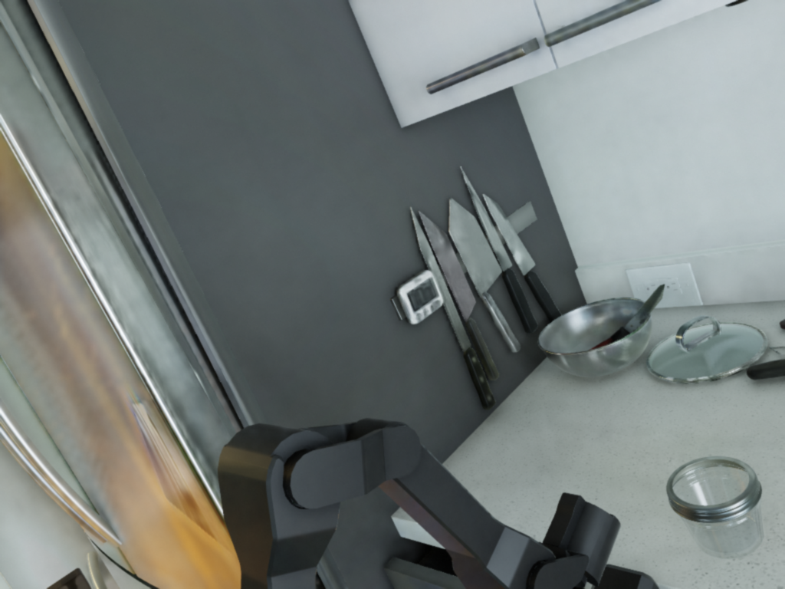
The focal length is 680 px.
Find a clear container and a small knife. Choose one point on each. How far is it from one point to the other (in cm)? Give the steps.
Clear container: pixel (714, 537), depth ≈ 68.1 cm
Small knife: pixel (501, 222), depth ≈ 122.3 cm
Offset across the image ≈ 39.2 cm
Depth offset = 122.3 - 68.1 = 54.2 cm
Total distance = √(offset across the image² + depth offset²) = √(39.2² + 54.2²) = 66.9 cm
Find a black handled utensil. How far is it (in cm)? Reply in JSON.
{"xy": [777, 370], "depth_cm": 92.5}
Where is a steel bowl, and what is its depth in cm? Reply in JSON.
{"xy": [585, 321], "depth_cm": 125.2}
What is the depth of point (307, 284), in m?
0.948
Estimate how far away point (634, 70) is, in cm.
112.8
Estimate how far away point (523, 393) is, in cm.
119.5
